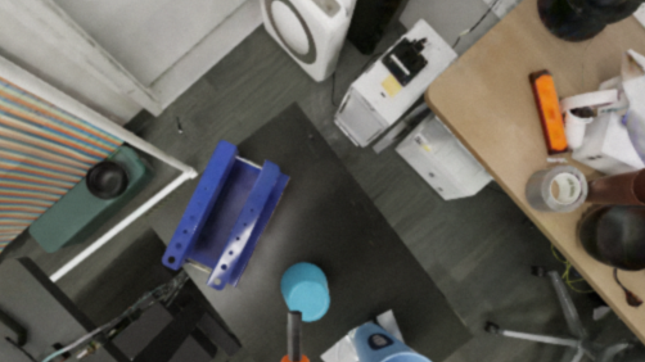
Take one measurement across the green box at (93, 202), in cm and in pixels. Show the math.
Physical span ≈ 22.9 cm
Endpoints: (77, 184), (109, 220)
Span in the image = √((109 - 77)² + (220 - 184)²) = 48 px
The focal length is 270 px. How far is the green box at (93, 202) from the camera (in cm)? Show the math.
Distance = focal length · physical span / span in the image = 270 · 22.9 / 48 = 128.8 cm
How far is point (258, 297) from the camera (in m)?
0.448
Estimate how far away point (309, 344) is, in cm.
44.9
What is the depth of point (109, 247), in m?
1.411
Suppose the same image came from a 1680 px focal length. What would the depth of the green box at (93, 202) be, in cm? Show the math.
Distance = focal length · physical span / span in the image = 1680 · 22.9 / 48 = 801.5 cm
